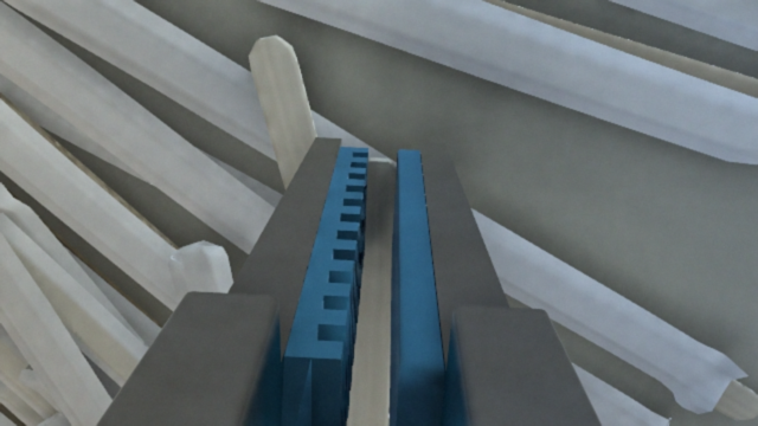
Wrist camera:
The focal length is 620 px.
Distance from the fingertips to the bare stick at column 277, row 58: 2.5 cm.
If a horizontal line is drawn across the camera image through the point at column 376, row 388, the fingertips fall above it.
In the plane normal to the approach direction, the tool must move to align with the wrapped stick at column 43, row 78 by 5.2 cm to the left and 1.4 cm up.
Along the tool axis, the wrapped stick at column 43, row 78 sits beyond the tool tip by 1.3 cm.
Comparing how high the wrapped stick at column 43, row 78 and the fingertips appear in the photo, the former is higher.
